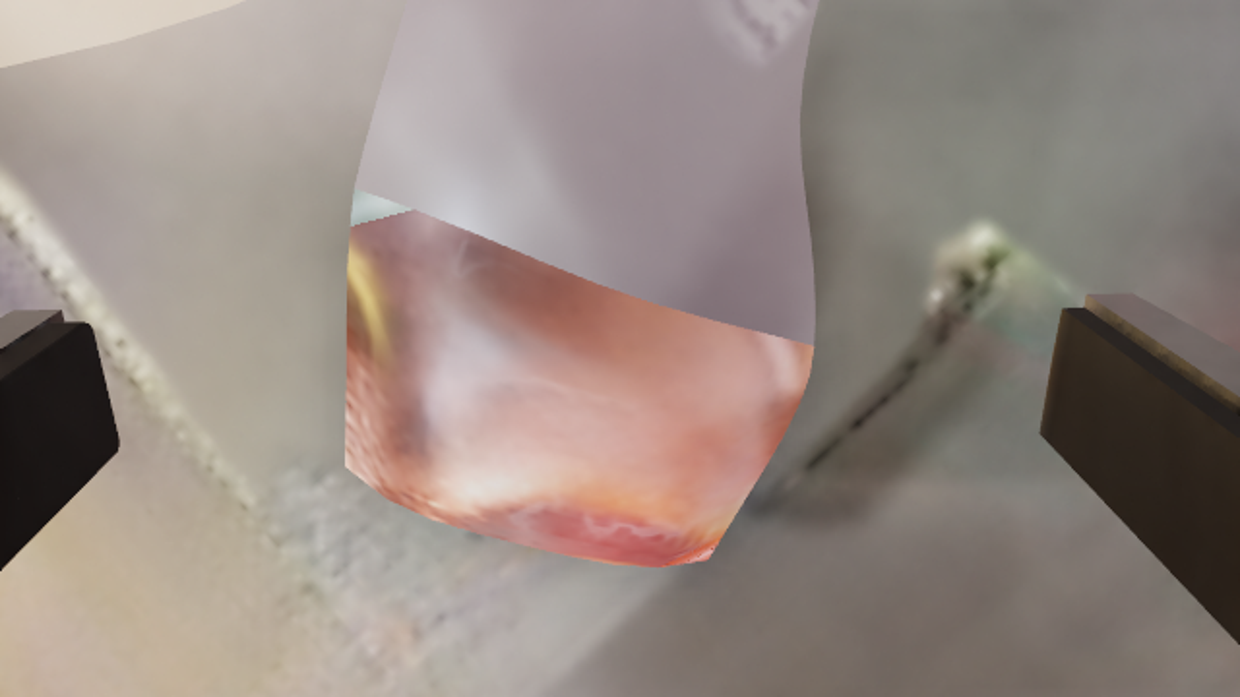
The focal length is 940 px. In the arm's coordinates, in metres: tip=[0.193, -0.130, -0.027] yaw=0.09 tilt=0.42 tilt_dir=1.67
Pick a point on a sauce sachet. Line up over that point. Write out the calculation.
Sauce sachet: pixel (620, 390)
Where the gripper would land: (592, 378)
Offset right in the image ≈ 0.004 m
Offset up in the image ≈ -0.001 m
Image right, in the arm's axes = (cos(yaw), sin(yaw)) = (cos(0.09), sin(0.09)) = (0.996, 0.090)
Image up, in the arm's axes = (-sin(yaw), cos(yaw)) = (-0.090, 0.996)
Move = offset right × image right + offset up × image up = 0.004 × (0.996, 0.090) + (-0.001) × (-0.090, 0.996) = (0.004, -0.001) m
Target = tip + move = (0.193, -0.130) + (0.004, -0.001) = (0.197, -0.131) m
Length of the move = √(0.004² + (-0.001)²) = 0.004 m
Lined up to begin with (within 0.02 m)? 0.004 < 0.02, so yes
